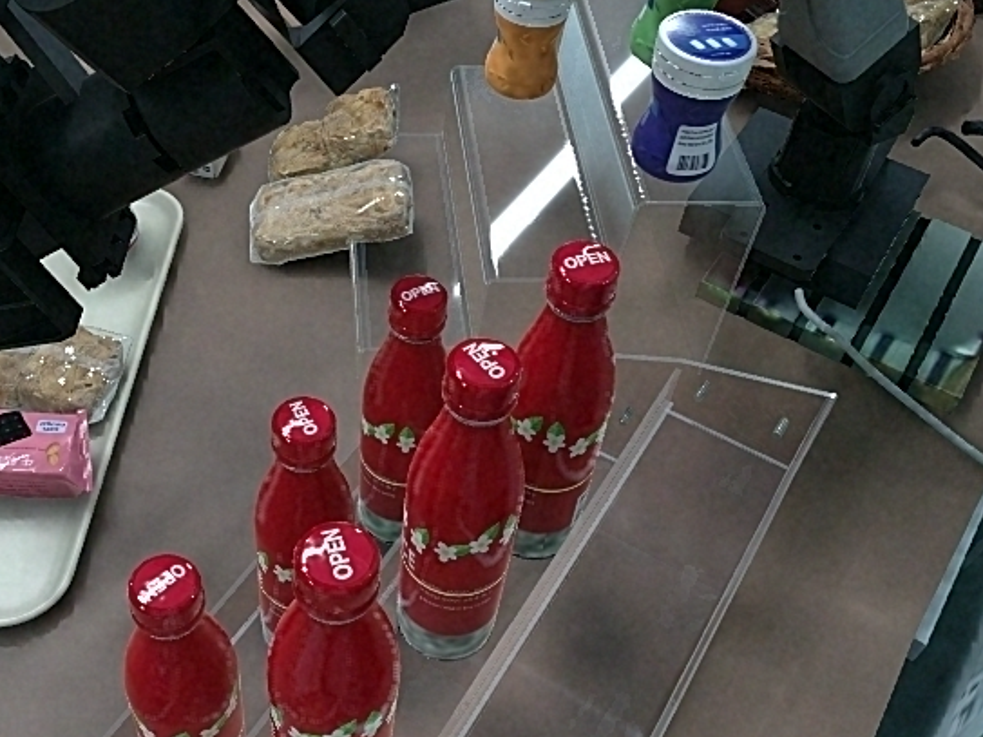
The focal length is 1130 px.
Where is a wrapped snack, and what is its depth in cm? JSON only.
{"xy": [308, 153], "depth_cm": 84.7}
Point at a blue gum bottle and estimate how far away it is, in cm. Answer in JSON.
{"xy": [687, 156], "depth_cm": 65.3}
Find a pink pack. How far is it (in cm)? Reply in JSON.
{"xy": [2, 455], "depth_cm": 65.5}
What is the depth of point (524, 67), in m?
0.796
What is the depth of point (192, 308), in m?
0.793
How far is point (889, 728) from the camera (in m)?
0.840
